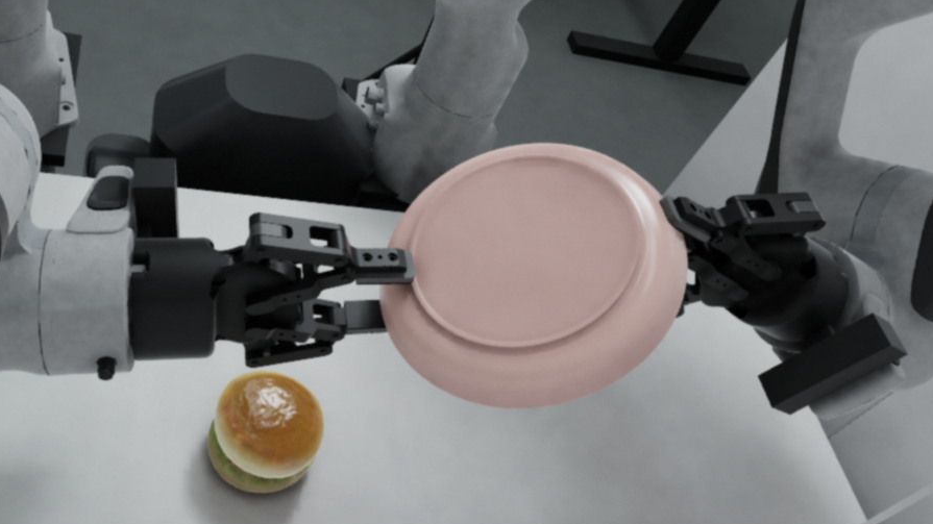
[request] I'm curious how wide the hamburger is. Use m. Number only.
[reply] 0.083
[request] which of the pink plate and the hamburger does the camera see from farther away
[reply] hamburger
